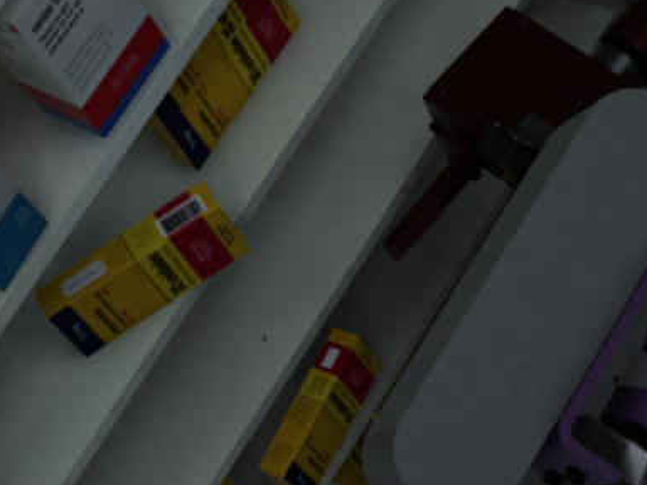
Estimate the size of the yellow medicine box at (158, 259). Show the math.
Actual size: about 12.0 cm
Edges: (57, 326), (227, 214)
Size in the image = sqrt((227 - 57)^2 + (326 - 214)^2) = 204 px
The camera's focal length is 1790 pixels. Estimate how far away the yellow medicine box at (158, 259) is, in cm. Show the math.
Distance = focal length * actual size / size in the image = 1790 * 12.0 / 204 = 105.3 cm
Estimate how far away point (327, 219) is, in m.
1.256
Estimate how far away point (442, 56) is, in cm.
128.6
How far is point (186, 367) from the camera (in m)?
1.239
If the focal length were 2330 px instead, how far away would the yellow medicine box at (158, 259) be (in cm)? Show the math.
Distance = focal length * actual size / size in the image = 2330 * 12.0 / 204 = 137.1 cm
